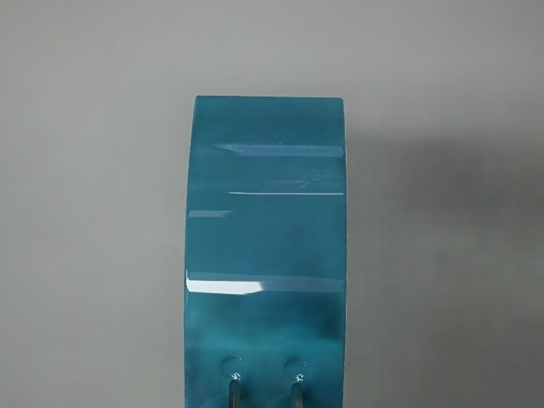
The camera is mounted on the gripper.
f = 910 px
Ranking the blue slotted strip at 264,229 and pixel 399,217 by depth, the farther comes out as pixel 399,217.
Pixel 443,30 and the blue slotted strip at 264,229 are 10.1 cm apart.
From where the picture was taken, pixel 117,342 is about 22.3 cm away.
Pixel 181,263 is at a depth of 21.8 cm.
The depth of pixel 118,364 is 22.6 cm.
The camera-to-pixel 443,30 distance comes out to 20.4 cm.
